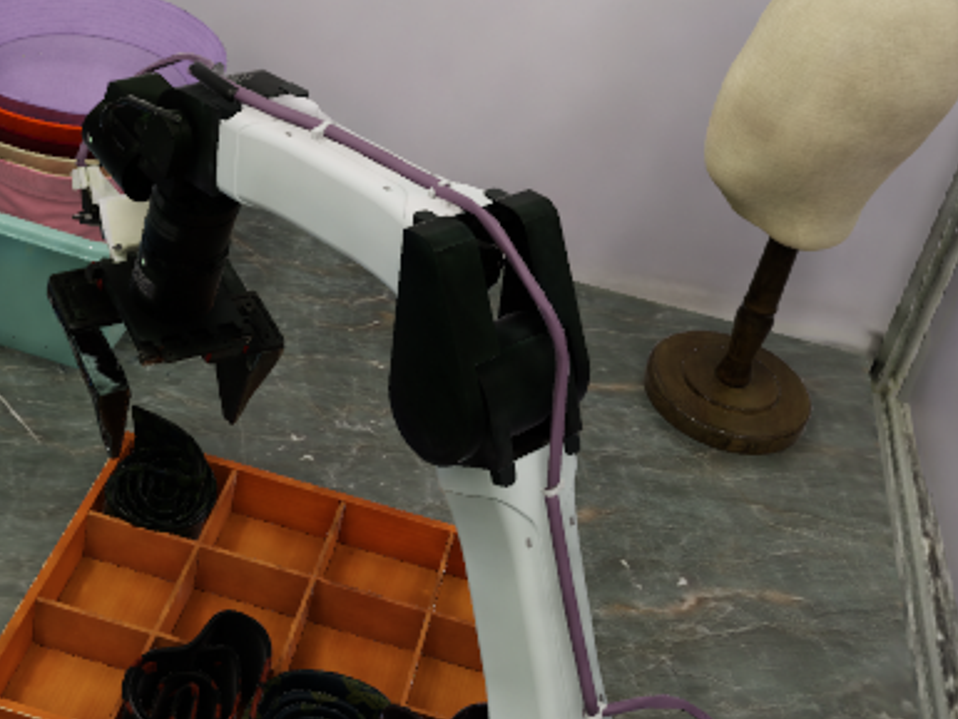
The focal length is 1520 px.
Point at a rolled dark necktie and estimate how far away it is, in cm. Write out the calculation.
Position in the image: (230, 645)
Edges: (134, 659), (261, 701)
Size in pixels = sqrt((261 - 134)^2 + (701 - 659)^2) = 134 px
Actual size: about 8.6 cm
Depth = focal length * actual size / size in pixels = 1520 * 8.6 / 134 = 97.6 cm
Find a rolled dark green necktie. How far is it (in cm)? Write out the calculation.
Position in the image: (160, 468)
Edges: (148, 529), (183, 427)
Size in pixels = sqrt((183 - 148)^2 + (529 - 427)^2) = 108 px
Actual size: about 8.2 cm
Depth = focal length * actual size / size in pixels = 1520 * 8.2 / 108 = 115.4 cm
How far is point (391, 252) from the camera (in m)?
0.811
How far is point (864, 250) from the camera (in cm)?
155.8
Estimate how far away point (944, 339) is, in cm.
153.1
